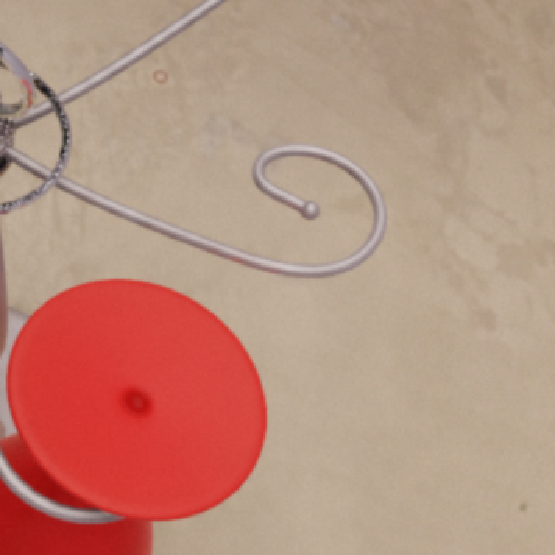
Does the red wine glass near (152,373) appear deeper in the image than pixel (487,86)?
No.
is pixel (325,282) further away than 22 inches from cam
Yes.
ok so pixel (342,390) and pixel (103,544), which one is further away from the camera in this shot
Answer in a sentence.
That's pixel (342,390).
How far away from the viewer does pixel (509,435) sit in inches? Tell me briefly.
Roughly 29.8 inches.
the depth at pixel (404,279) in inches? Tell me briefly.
Around 30.8 inches.
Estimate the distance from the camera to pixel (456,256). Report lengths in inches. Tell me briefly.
Approximately 31.4 inches.
